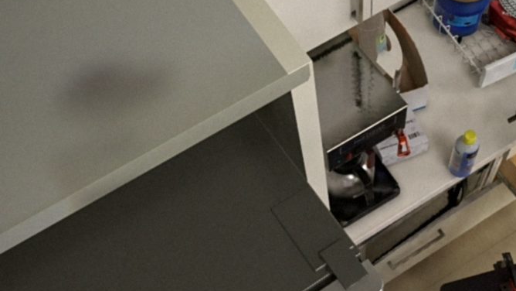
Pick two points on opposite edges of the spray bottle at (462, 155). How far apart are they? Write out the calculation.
Actual size ≈ 6.6 cm
Edges: (452, 152), (475, 160)
Size in the image = √((475 − 452)² + (160 − 152)²) = 24 px
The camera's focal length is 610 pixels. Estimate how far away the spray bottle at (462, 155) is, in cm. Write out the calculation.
Distance = focal length × actual size ÷ size in the image = 610 × 6.6 ÷ 24 = 167.8 cm
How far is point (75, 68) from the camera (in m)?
0.910
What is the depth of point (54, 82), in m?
0.902
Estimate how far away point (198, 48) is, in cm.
90.4
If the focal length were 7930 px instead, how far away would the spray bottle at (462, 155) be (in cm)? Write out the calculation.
Distance = focal length × actual size ÷ size in the image = 7930 × 6.6 ÷ 24 = 2180.8 cm
